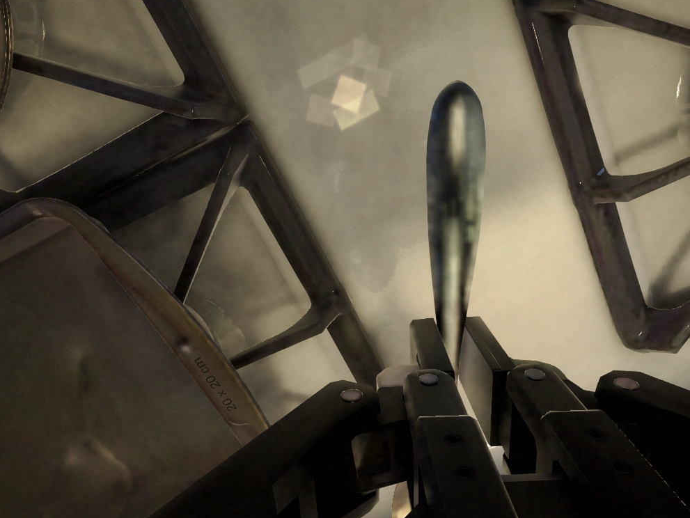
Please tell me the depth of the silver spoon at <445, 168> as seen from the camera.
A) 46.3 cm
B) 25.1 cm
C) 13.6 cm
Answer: C
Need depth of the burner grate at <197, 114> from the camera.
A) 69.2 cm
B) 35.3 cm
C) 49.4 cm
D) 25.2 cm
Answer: D
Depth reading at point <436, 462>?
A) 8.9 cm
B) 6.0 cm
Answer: A
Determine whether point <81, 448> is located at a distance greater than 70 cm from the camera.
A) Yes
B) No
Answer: B
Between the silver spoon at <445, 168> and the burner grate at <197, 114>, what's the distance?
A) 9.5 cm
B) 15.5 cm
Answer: B
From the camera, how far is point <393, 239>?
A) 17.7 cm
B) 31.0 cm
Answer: B
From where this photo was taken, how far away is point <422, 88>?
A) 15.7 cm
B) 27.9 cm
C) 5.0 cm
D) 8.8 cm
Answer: B
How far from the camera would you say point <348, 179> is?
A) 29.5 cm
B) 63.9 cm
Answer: A
